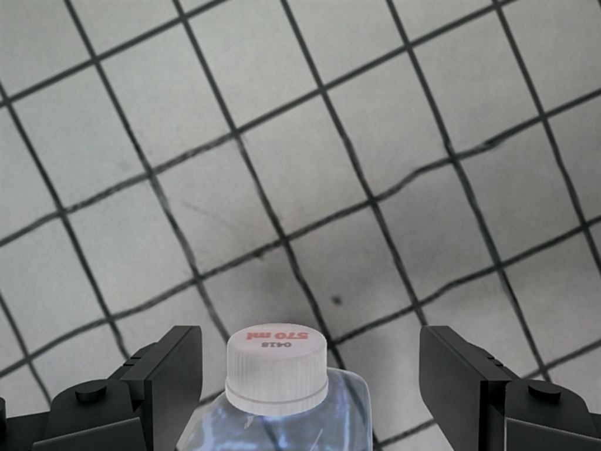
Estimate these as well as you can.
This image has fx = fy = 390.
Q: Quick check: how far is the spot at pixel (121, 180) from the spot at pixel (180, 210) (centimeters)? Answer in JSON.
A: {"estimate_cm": 2.6}
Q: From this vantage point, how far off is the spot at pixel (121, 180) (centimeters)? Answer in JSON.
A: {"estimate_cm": 15.4}
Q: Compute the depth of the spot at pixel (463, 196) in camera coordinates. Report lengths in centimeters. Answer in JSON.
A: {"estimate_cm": 15.5}
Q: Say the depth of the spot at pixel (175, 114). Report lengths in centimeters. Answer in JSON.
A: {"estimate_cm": 15.2}
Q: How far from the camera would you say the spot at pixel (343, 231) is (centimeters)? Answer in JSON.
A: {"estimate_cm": 15.7}
